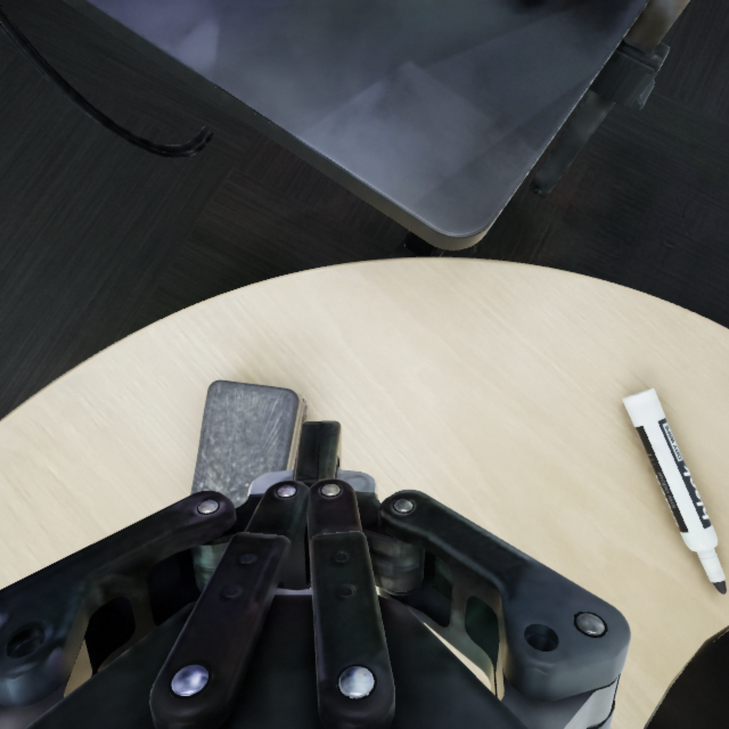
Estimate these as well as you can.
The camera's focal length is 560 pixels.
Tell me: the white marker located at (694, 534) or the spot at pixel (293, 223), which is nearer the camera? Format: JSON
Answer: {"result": "white marker located at (694, 534)"}
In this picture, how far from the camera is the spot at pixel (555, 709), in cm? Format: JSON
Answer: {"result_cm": 9.4}
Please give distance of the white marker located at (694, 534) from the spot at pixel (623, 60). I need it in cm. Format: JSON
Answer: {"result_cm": 28.6}
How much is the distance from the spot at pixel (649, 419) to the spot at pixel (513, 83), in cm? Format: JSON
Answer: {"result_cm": 20.0}
